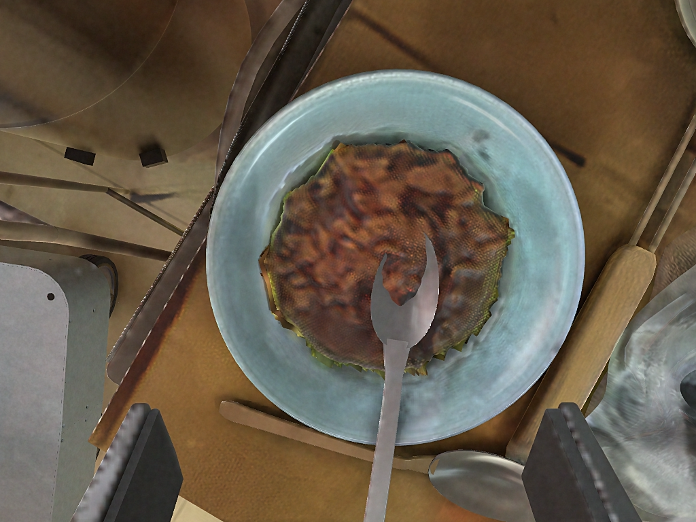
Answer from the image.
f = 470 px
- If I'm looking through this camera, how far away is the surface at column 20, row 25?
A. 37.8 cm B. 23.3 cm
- A. 37.8 cm
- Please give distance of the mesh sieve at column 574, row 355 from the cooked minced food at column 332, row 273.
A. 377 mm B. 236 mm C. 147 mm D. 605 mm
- C. 147 mm
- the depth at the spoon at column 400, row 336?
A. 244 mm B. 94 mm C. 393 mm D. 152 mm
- A. 244 mm
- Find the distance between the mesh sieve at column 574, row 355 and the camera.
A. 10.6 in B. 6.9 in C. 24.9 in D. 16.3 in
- A. 10.6 in
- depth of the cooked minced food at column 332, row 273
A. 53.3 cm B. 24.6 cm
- B. 24.6 cm
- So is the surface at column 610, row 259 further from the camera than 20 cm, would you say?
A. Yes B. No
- A. Yes
